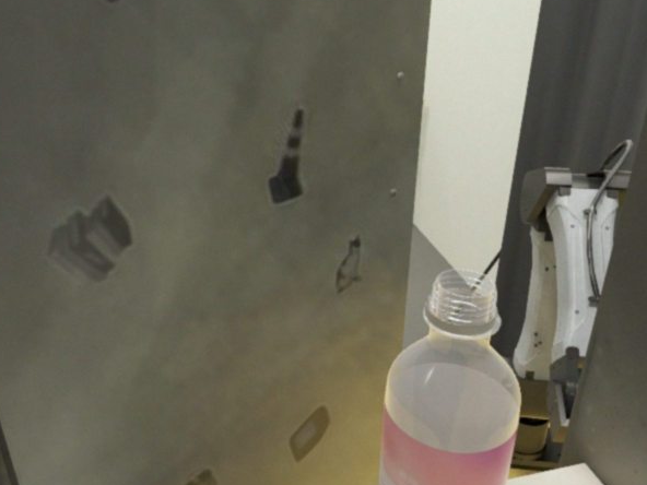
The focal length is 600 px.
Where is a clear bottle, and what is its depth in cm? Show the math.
Pixel: (427, 421)
Endpoints: (383, 412), (519, 420)
Span in pixels = √((519 - 383)² + (420 - 412)²) = 136 px
True span ≈ 5.9 cm
Distance = focal length · true span / span in pixels = 600 · 5.9 / 136 = 26.0 cm
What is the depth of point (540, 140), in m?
1.92
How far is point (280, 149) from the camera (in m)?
0.38
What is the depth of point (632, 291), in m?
0.36
